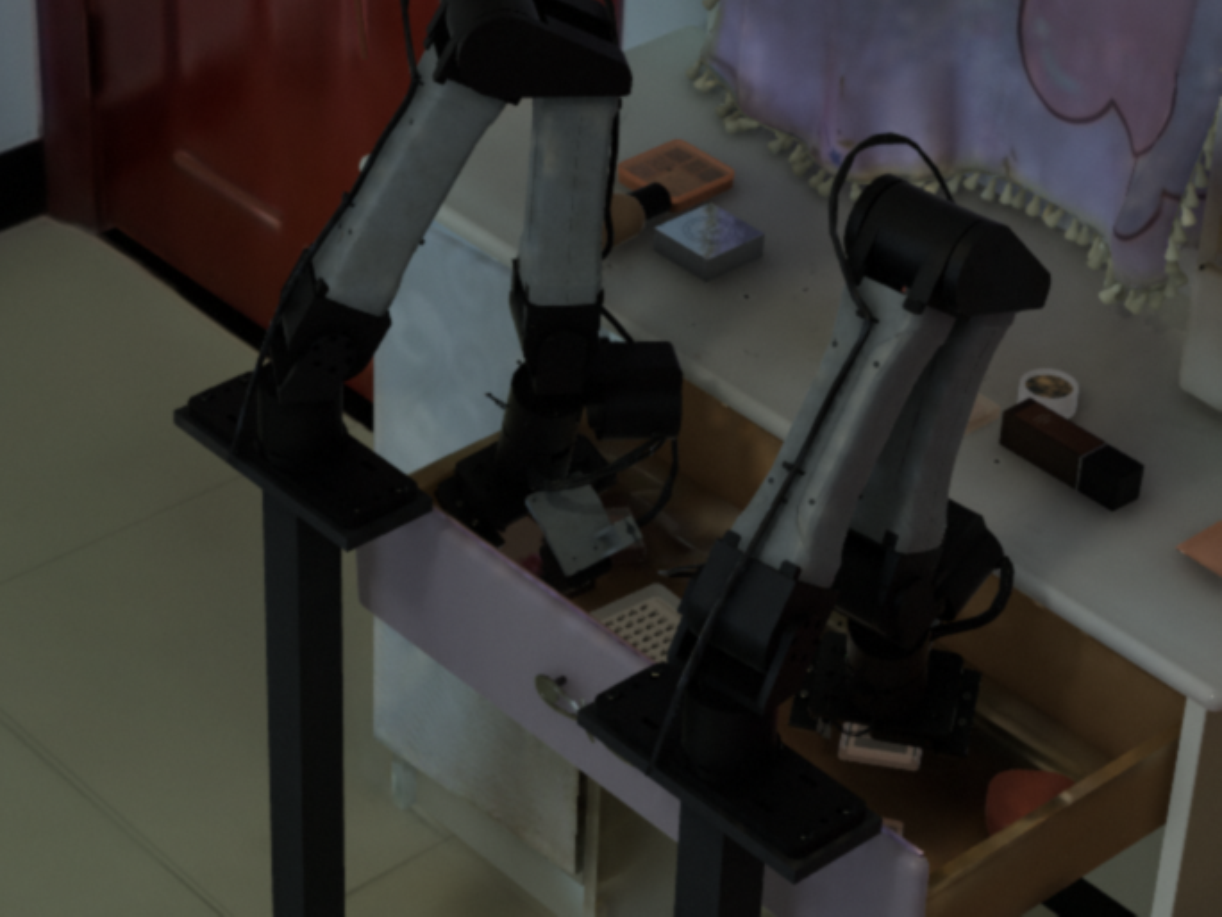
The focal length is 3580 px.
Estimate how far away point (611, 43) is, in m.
2.480
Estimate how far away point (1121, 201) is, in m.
2.820
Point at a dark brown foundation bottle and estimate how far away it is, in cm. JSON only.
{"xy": [1031, 426], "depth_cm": 266.7}
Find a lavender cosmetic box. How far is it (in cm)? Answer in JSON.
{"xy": [720, 242], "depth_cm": 289.0}
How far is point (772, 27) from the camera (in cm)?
303.0
